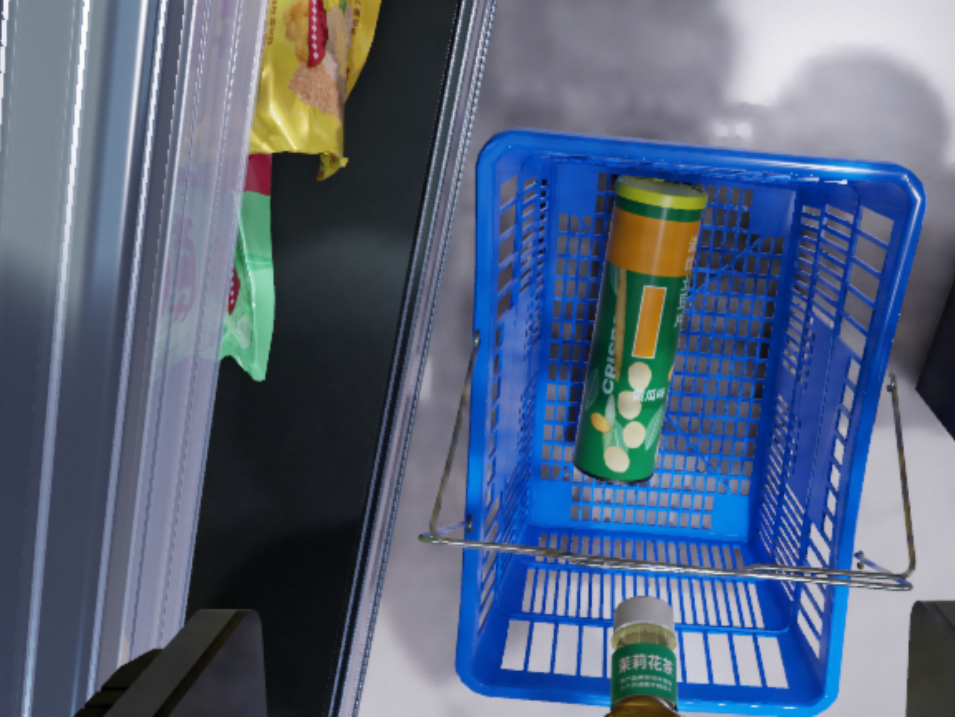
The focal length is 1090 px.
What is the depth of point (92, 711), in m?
0.120
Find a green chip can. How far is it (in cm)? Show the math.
Position in the image: (620, 375)
Edge pixels: (606, 482), (658, 205)
Size in the image = sqrt((658 - 606)^2 + (482 - 205)^2) = 282 px
Real size: about 22.2 cm
Distance from the camera = focal length * real size / size in the image = 1090 * 22.2 / 282 = 85.8 cm
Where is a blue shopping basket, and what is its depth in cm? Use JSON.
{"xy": [813, 445], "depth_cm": 81.1}
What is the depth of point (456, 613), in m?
0.989
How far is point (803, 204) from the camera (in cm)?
85.1
